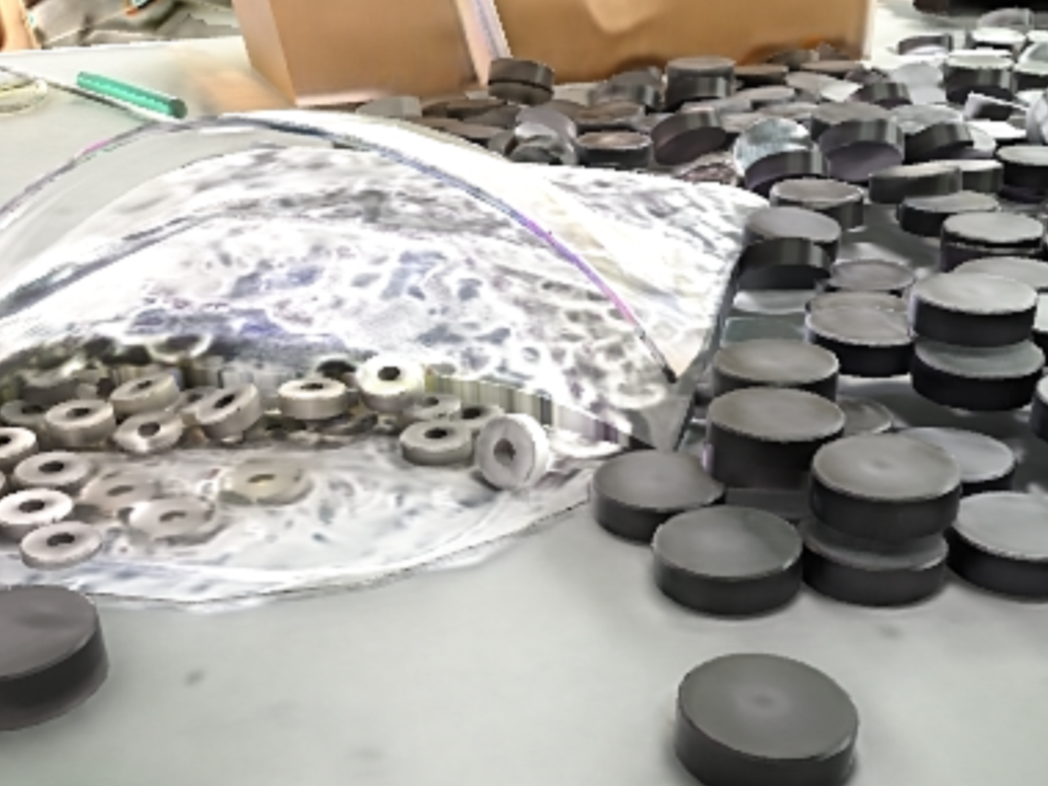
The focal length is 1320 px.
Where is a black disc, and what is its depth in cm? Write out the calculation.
Position in the image: (754, 712)
Opposite edges: (673, 729), (857, 729)
Apparent span = 857 - 673 = 184 px
True span ~ 3.3 cm
Distance = focal length * true span / apparent span = 1320 * 3.3 / 184 = 23.7 cm
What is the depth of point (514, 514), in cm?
32.8
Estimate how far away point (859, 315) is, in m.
0.38
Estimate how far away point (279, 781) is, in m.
0.25
